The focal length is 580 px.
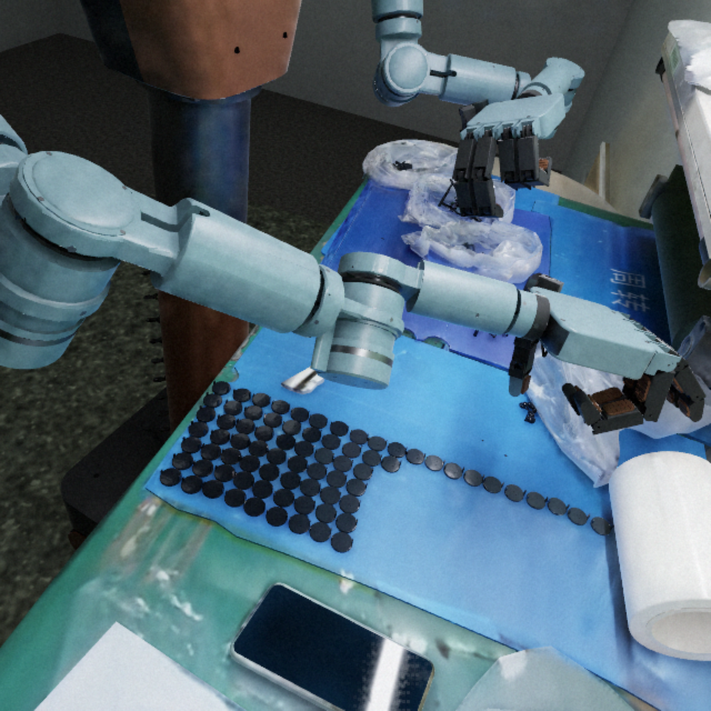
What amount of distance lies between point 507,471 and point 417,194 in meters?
0.59

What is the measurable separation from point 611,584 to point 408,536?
0.22 metres

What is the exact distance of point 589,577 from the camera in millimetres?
607

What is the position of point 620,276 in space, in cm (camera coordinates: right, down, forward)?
(47.8, -14.3, 105.5)

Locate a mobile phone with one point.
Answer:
[289, 630]

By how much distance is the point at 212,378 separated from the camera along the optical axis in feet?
3.48

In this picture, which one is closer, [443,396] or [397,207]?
[443,396]

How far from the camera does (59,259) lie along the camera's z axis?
13.77 inches

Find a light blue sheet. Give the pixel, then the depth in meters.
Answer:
(480, 580), 0.586 meters

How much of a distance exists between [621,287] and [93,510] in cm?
115.8

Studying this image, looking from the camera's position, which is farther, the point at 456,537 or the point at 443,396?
the point at 443,396

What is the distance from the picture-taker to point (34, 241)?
346 millimetres

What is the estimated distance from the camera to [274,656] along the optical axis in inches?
19.57

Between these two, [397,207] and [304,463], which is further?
[397,207]

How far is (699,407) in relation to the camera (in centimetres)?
59.5

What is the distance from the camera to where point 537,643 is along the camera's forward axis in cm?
54.8

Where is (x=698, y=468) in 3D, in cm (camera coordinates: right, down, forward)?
(34.8, 11.4, 59.3)

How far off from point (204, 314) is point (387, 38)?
0.53 meters

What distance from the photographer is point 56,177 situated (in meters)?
0.34
